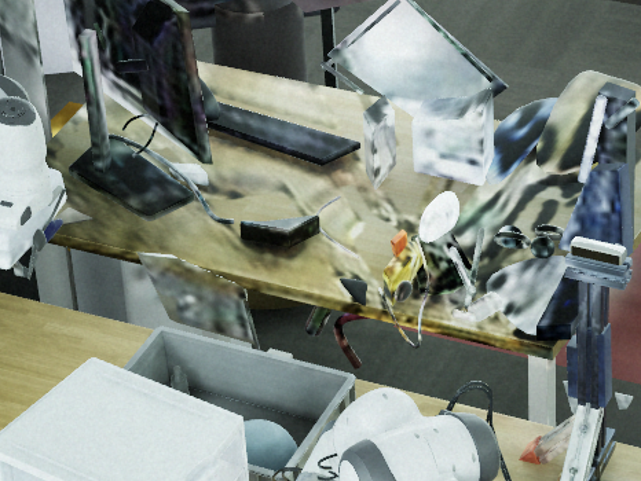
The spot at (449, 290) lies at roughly 4.88 m from the camera.
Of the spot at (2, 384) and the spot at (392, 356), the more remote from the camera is the spot at (392, 356).
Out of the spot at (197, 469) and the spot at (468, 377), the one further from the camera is the spot at (468, 377).
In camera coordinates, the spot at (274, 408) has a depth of 4.62 m.
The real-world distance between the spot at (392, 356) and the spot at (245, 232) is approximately 1.02 m.
